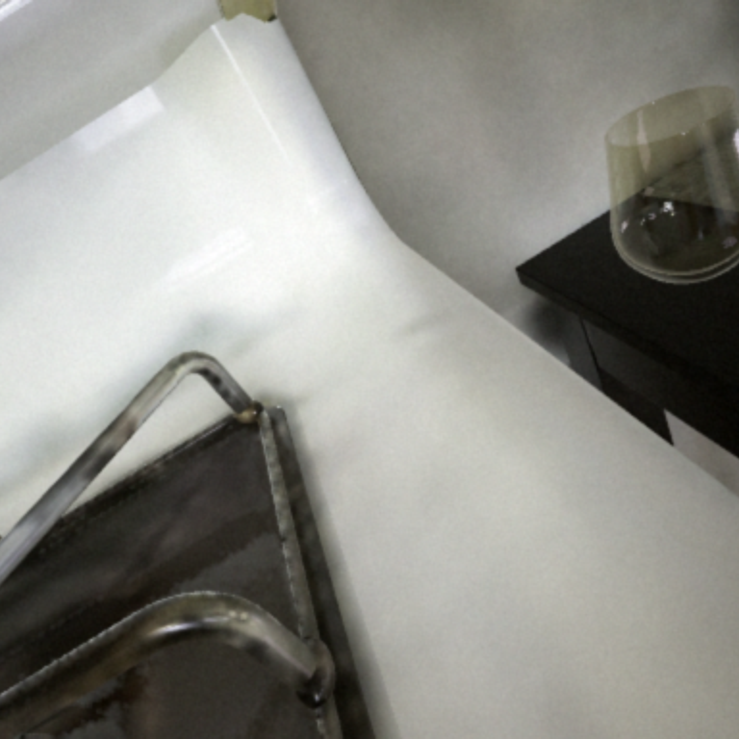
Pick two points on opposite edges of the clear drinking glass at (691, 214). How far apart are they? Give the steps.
Physical size ≈ 12.1 cm
Endpoints: (653, 100), (712, 277)
Size in the image = √((712 − 653)² + (277 − 100)²) = 187 px
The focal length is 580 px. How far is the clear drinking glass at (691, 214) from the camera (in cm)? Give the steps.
Distance = focal length × physical size ÷ size in the image = 580 × 12.1 ÷ 187 = 37.5 cm
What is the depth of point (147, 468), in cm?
19.9
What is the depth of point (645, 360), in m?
0.422
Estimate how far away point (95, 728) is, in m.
0.149
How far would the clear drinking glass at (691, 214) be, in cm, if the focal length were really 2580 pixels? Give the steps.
Distance = focal length × physical size ÷ size in the image = 2580 × 12.1 ÷ 187 = 166.9 cm
